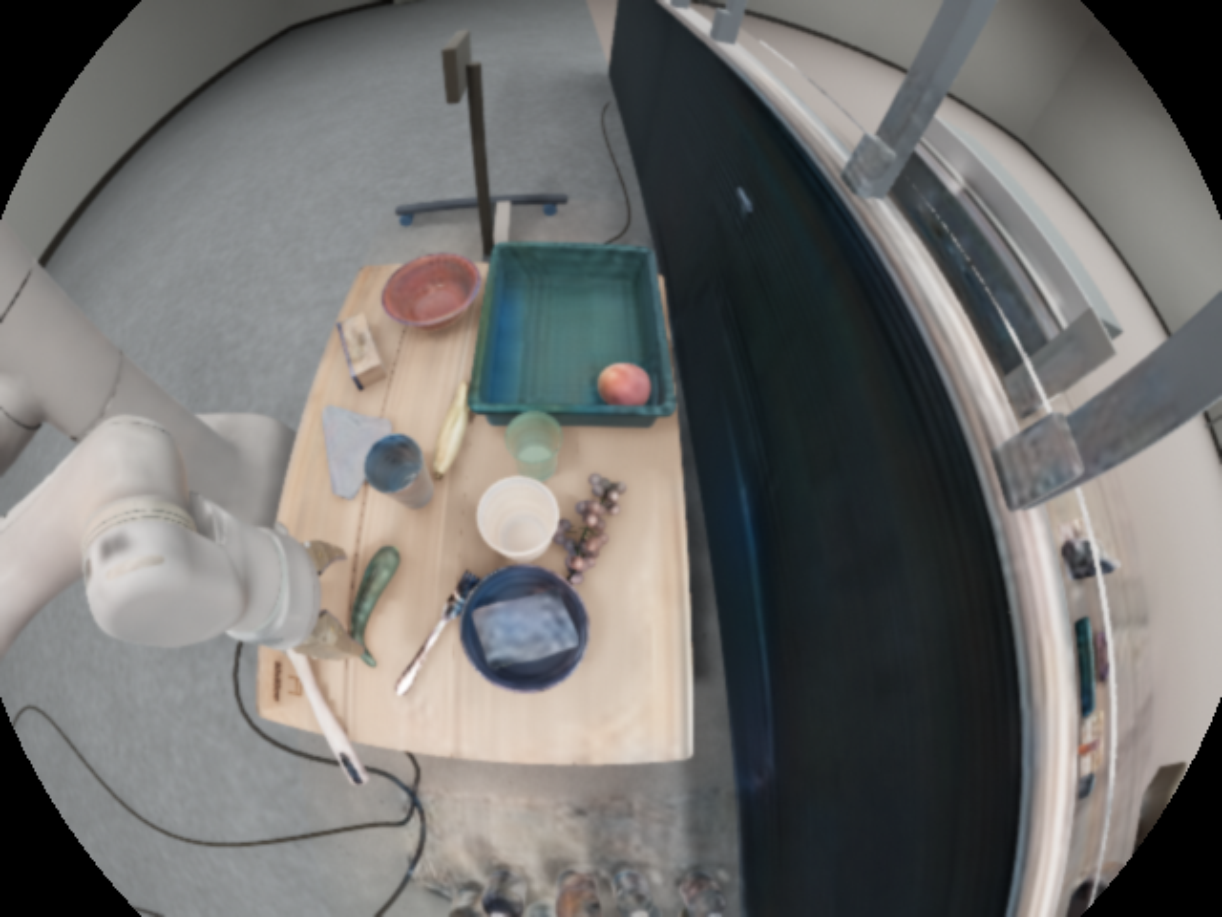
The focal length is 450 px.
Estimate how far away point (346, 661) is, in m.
0.47
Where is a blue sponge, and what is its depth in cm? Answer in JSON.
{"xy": [499, 621], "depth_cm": 46.3}
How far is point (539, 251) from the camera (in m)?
0.69
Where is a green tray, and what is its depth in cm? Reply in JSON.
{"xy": [531, 285], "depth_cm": 73.9}
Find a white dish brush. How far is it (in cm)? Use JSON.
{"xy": [298, 660], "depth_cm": 43.3}
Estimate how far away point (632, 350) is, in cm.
70.3
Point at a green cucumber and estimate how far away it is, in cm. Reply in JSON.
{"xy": [379, 574], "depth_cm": 49.3}
